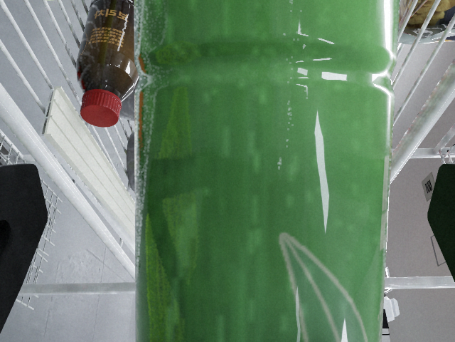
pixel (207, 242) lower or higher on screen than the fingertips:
lower
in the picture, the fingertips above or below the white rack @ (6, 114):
below
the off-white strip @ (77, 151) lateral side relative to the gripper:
left
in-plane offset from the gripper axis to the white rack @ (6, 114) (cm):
left by 13.7, down by 2.8
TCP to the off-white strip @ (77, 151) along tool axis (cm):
22.0
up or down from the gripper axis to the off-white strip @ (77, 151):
down
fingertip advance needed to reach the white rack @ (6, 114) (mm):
150
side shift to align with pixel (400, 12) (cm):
right by 14.7
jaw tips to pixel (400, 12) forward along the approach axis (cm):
28.3
